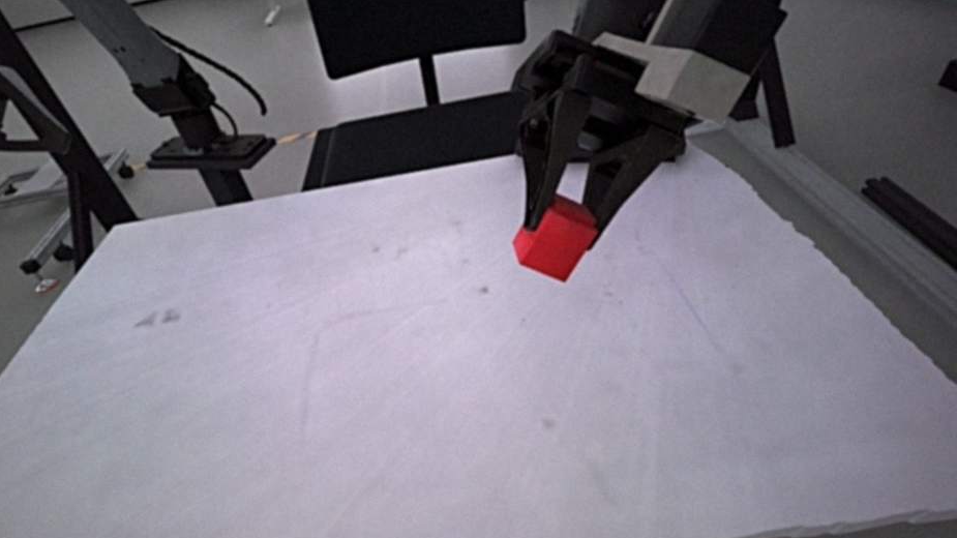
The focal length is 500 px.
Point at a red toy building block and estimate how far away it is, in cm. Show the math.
Position in the image: (554, 248)
Opposite edges: (533, 269), (577, 202)
Span in pixels = √((577 − 533)² + (269 − 202)²) = 80 px
True span ≈ 4.9 cm
Distance = focal length × true span / span in pixels = 500 × 4.9 / 80 = 30.6 cm
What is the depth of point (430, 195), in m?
0.63
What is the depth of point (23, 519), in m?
0.38
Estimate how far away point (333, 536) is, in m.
0.33
